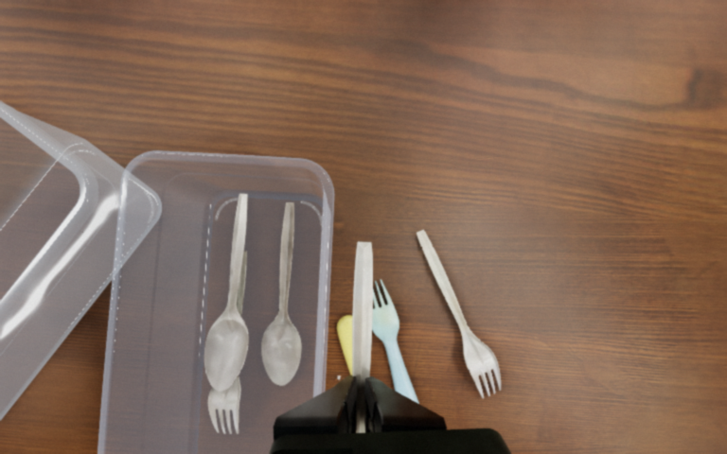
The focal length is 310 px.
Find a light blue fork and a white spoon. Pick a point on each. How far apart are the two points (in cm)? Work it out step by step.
Light blue fork: at (382, 326), depth: about 28.2 cm
White spoon: at (278, 360), depth: about 27.5 cm
Offset across the image: about 9.6 cm
Depth offset = 28.2 - 27.5 = 0.7 cm
Distance = sqrt(offset across the image^2 + depth offset^2) = sqrt(9.6^2 + 0.7^2) = 9.6 cm
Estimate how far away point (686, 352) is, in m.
0.300
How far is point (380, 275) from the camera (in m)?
0.296
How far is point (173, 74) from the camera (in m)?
0.297
